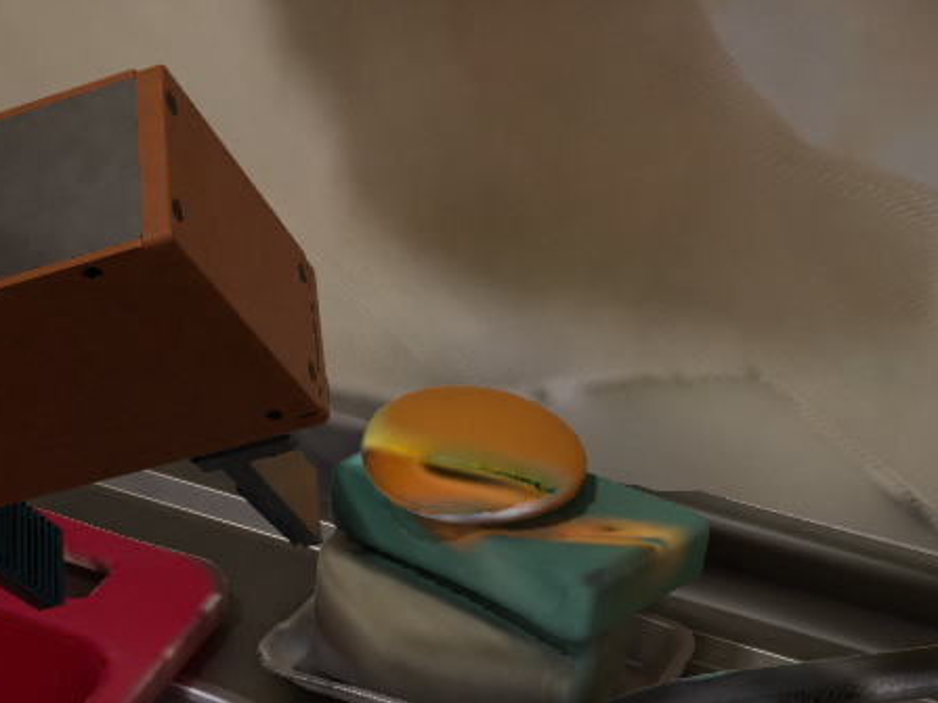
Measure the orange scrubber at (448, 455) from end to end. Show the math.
Physical size ≈ 7.7 cm
Endpoints: (360, 455), (585, 455)
Size in pixels = 585 − 360 = 225 px
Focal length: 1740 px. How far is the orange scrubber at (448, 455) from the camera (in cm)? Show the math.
Depth = focal length × physical size / size in pixels = 1740 × 7.7 / 225 = 59.5 cm
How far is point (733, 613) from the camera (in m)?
0.685
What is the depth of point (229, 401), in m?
0.391
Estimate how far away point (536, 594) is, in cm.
57.6
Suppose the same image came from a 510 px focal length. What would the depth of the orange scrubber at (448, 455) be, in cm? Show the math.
Depth = focal length × physical size / size in pixels = 510 × 7.7 / 225 = 17.5 cm
